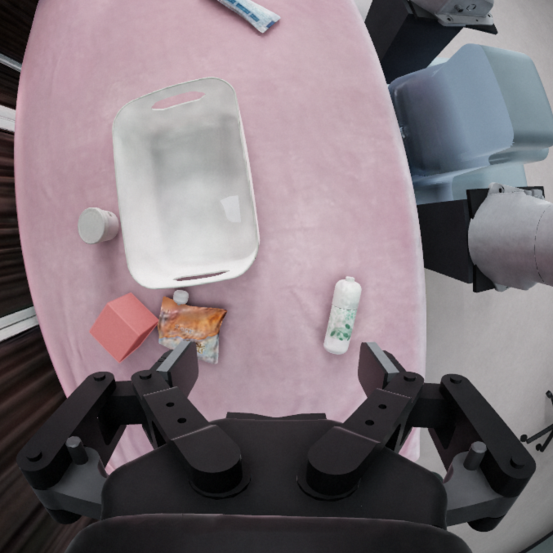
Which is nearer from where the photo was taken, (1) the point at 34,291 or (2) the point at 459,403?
(2) the point at 459,403

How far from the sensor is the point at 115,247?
420 mm

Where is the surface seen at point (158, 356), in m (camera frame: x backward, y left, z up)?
(-0.452, 0.201, -0.138)

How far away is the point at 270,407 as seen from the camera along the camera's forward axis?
0.46 m

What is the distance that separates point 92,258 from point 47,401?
15.25 inches

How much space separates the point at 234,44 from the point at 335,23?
0.564 feet

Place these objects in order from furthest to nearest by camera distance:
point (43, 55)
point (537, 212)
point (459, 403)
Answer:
point (43, 55) → point (537, 212) → point (459, 403)

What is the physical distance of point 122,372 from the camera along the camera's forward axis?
1.518 feet

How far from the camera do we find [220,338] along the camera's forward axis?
0.44 meters

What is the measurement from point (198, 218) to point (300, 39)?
0.34m

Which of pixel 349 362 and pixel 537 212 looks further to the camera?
pixel 349 362

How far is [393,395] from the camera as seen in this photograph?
7.9 centimetres

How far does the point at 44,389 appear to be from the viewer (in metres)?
0.47

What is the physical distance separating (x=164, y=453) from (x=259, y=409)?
44.1 cm

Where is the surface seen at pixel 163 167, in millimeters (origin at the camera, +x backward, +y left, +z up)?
(-392, 171, 165)

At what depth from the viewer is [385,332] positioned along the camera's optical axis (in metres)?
0.43

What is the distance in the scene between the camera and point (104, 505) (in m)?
0.04
